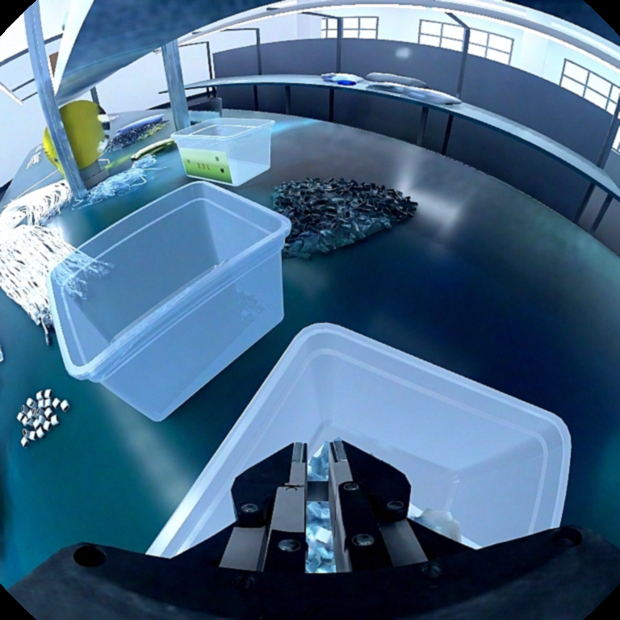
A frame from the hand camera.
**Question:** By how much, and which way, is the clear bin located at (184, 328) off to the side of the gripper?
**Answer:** For the clear bin located at (184, 328): 9.5 cm to the left.

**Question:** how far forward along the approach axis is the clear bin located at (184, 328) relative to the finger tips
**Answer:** It's 8.0 cm.

